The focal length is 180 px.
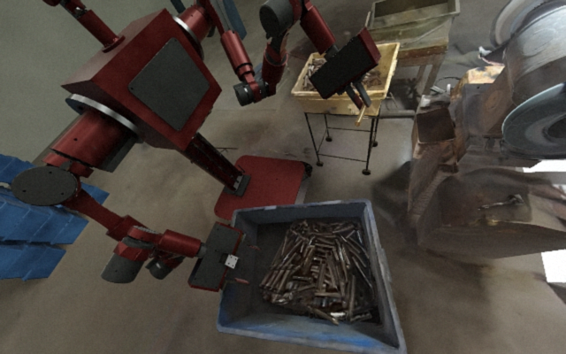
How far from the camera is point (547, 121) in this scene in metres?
0.41

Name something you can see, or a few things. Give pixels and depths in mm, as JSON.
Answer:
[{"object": "rusty open-top container", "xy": [440, 126], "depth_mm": 799}]

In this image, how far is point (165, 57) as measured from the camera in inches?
20.64

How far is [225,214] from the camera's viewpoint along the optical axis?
1291 mm

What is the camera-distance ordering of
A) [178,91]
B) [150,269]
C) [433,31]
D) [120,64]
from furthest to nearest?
[433,31] > [150,269] > [178,91] > [120,64]

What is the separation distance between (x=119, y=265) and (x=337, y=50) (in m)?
0.66

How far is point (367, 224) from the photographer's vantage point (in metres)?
0.54

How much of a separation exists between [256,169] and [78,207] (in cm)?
98.1

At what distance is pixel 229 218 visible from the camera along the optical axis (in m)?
1.26

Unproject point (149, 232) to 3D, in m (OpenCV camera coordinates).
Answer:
(-0.293, 0.121, 0.395)

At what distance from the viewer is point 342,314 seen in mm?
501

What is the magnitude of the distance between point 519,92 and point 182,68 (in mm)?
952

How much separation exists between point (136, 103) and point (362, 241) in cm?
76.6

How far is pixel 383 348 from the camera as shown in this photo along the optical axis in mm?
377

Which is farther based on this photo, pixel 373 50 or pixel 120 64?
pixel 120 64

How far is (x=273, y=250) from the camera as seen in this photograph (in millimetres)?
688

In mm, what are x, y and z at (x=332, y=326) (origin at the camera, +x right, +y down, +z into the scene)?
(136, 412, 497)

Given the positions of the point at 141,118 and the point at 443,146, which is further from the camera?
the point at 443,146
